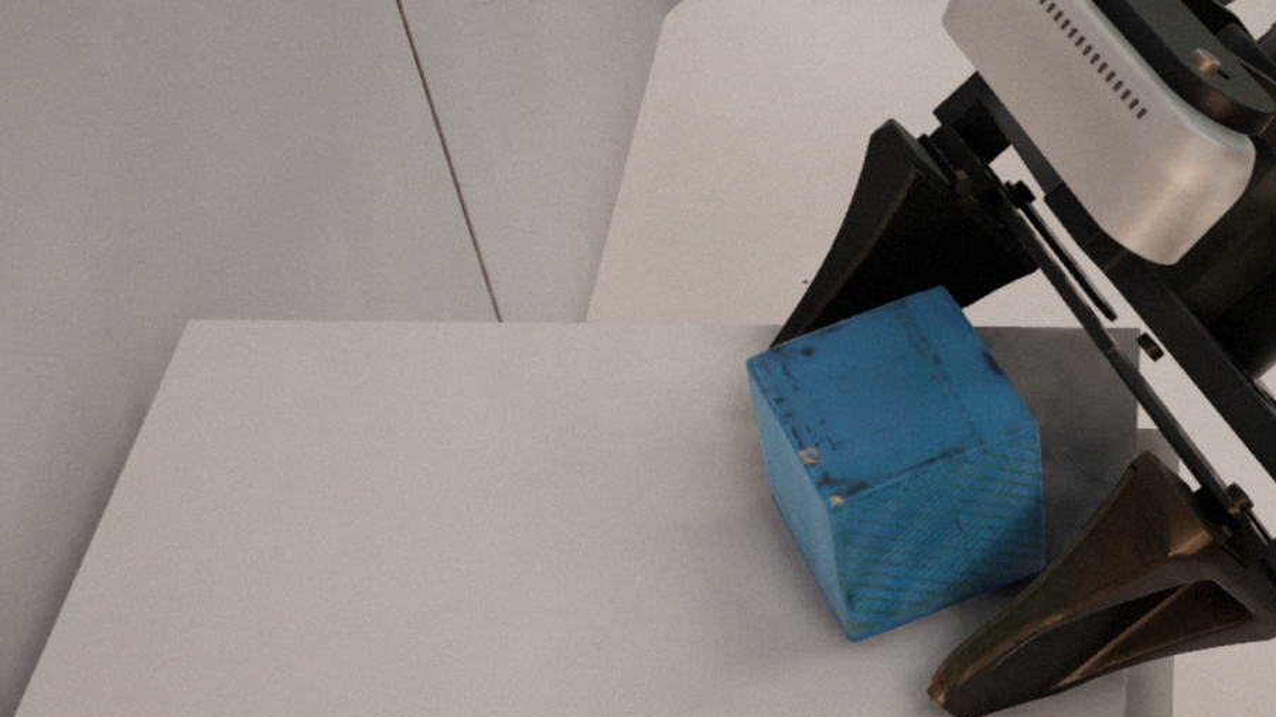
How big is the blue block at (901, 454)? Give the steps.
Physical size ≈ 7.0 cm
Edge pixels: (848, 318), (960, 602)
Apparent size = √((960 − 848)² + (602 − 318)²) = 305 px
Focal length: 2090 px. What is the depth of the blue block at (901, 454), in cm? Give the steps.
Distance from the camera = focal length × physical size / apparent size = 2090 × 7.0 / 305 = 48.0 cm
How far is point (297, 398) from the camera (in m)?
0.56
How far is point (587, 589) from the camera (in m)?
0.50
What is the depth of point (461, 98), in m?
0.87
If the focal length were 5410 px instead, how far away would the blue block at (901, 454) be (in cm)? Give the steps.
Distance from the camera = focal length × physical size / apparent size = 5410 × 7.0 / 305 = 124.2 cm
